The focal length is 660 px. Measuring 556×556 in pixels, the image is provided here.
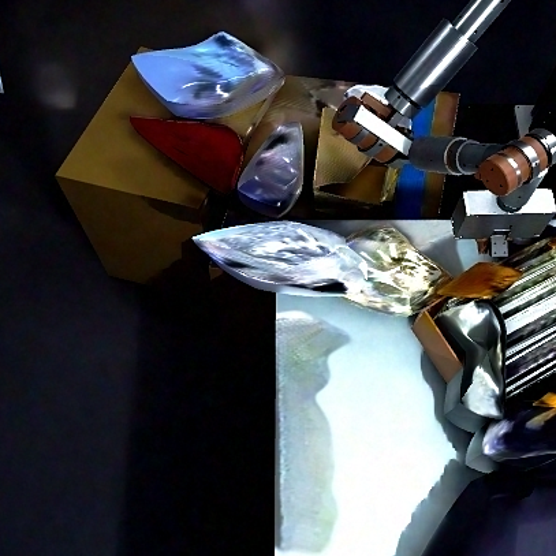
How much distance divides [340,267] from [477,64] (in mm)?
1694

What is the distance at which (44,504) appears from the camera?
1.873 meters

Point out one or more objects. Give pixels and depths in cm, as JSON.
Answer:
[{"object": "red triangular wedge", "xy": [221, 167], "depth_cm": 158.6}, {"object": "long white bag", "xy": [294, 271], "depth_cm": 120.6}, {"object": "blue white plastic bag", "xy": [215, 62], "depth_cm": 165.5}]

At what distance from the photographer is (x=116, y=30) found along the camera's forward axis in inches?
103.16

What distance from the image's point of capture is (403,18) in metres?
2.658

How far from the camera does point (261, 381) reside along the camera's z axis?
2.026 metres

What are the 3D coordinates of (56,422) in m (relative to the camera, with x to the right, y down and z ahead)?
(-0.661, 0.433, 1.971)

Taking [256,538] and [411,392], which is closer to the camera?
[411,392]

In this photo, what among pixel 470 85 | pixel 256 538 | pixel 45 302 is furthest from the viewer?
pixel 470 85

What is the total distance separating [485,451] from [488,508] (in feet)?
0.294

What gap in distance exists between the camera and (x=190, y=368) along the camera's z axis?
2044 millimetres

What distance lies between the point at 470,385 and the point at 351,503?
0.977 ft

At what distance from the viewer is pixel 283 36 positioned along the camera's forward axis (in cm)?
261.5

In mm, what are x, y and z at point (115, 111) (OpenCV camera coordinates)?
(-421, -431, 1730)

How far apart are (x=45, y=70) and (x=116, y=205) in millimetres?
1125

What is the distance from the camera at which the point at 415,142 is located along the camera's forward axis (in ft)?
3.581

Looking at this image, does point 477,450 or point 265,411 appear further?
point 265,411

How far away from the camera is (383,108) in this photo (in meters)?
1.123
